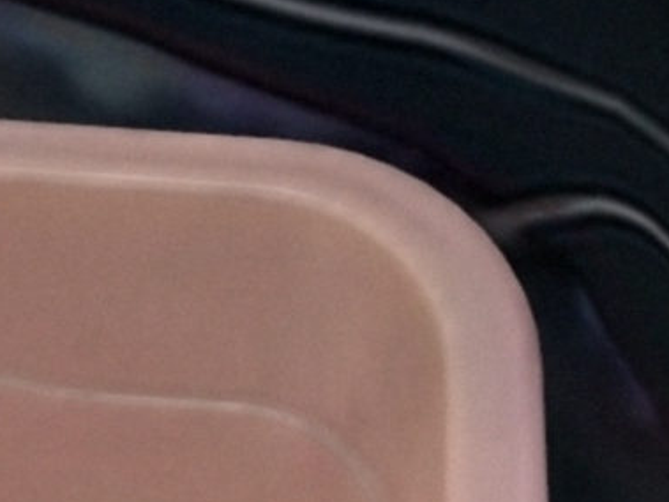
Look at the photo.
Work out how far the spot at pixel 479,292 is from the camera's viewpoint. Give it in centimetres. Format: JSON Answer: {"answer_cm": 17.6}
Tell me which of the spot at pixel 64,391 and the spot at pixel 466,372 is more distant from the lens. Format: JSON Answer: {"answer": "spot at pixel 64,391"}
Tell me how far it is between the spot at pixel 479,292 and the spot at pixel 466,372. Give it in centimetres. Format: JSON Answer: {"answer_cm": 1.4}
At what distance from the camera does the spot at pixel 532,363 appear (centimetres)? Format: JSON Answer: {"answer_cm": 16.9}
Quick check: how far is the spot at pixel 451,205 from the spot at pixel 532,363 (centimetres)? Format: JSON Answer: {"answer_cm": 2.9}
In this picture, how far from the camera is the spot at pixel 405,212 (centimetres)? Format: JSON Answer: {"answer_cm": 18.5}
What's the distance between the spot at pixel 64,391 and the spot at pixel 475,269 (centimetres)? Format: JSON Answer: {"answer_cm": 8.1}
